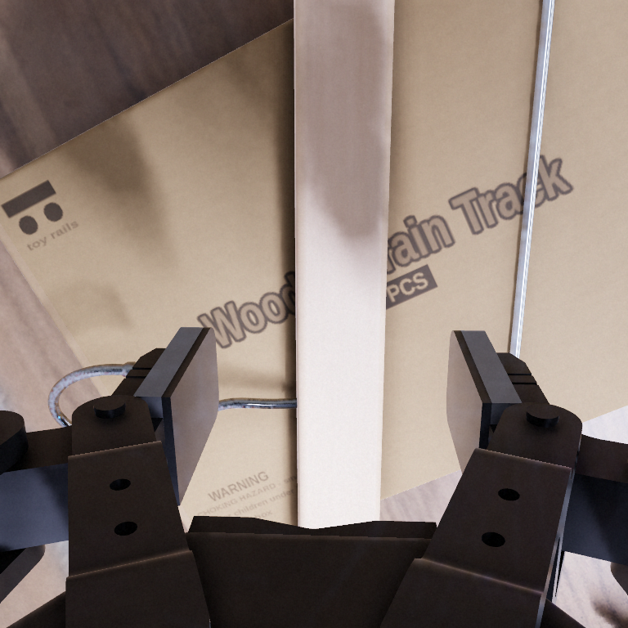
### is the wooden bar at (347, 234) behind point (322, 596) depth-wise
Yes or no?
yes

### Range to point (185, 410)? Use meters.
0.131 meters

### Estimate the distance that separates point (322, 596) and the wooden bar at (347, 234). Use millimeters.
126 millimeters

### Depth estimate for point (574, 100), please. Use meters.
0.189 meters

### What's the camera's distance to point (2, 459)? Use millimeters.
105 millimeters

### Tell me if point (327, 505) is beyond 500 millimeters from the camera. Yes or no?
no

